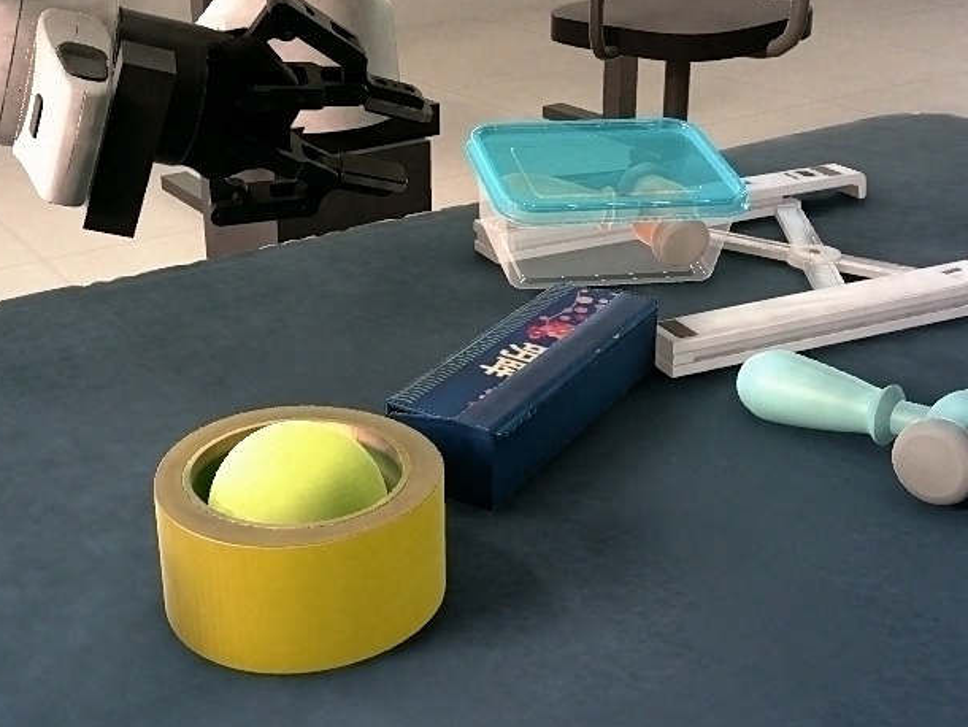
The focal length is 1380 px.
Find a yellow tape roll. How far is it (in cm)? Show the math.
Pixel: (314, 575)
Opposite edges: (159, 541), (444, 537)
Span in pixels = √((444 − 159)² + (541 − 537)²) = 285 px
Physical span ≈ 9.8 cm
Distance from the camera = focal length × physical span / span in pixels = 1380 × 9.8 / 285 = 47.5 cm
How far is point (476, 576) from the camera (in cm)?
51.1
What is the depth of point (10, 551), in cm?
53.8
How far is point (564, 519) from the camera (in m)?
0.547
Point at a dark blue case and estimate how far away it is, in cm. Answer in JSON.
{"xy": [505, 416], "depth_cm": 55.3}
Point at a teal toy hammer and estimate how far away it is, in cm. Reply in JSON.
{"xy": [944, 464], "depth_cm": 53.3}
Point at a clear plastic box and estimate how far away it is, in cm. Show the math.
Pixel: (578, 245)
Opposite edges: (485, 230), (714, 265)
Span in pixels = √((714 − 485)² + (265 − 230)²) = 232 px
Physical span ≈ 12.9 cm
Distance from the camera = focal length × physical span / span in pixels = 1380 × 12.9 / 232 = 76.7 cm
